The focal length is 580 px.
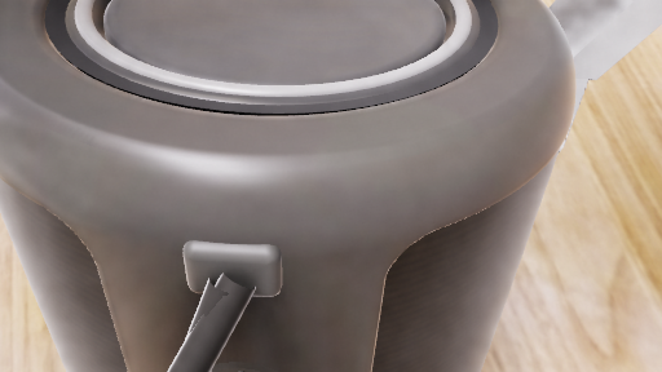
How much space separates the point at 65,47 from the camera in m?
0.06

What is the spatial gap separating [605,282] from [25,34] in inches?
8.39

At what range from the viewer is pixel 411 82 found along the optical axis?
61 millimetres

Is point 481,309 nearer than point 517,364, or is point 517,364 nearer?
point 481,309

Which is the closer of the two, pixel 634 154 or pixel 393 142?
pixel 393 142

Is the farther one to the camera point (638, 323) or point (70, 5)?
point (638, 323)

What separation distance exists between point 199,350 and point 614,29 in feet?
0.26

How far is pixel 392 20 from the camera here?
74 millimetres

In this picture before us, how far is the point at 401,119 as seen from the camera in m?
0.05

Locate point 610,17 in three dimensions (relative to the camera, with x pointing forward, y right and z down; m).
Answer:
(0.091, 0.044, -0.027)

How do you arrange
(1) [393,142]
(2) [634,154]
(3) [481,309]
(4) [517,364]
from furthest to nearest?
(2) [634,154], (4) [517,364], (3) [481,309], (1) [393,142]

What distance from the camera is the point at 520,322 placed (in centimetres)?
21.1

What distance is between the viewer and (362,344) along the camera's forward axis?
6.0 cm

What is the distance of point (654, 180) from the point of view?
238 millimetres

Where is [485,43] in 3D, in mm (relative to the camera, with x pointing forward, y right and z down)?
(69, 18, -17)

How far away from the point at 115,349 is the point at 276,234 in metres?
0.03

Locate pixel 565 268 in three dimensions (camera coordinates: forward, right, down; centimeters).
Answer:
(22.0, 8.9, 3.1)

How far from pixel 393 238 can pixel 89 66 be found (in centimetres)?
3.6

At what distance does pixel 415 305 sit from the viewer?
0.198ft

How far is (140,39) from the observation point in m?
0.07

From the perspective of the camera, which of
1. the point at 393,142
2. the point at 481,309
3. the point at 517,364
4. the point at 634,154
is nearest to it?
the point at 393,142

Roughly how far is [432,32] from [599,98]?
0.21 metres

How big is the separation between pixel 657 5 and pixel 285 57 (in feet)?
0.20
